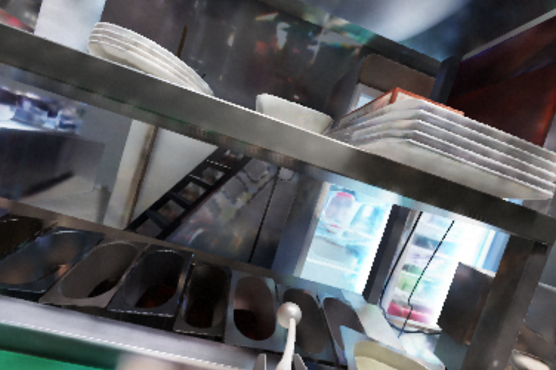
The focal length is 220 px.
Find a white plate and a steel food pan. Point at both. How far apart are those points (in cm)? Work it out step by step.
White plate: pixel (399, 114), depth ≈ 26.0 cm
Steel food pan: pixel (212, 278), depth ≈ 51.1 cm
Offset across the image ≈ 42.2 cm
Depth offset = 51.1 − 26.0 = 25.1 cm
Distance = √(offset across the image² + depth offset²) = √(42.2² + 25.1²) = 49.1 cm
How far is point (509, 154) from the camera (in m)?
0.268
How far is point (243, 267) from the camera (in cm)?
55.5
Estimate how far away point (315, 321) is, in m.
0.479
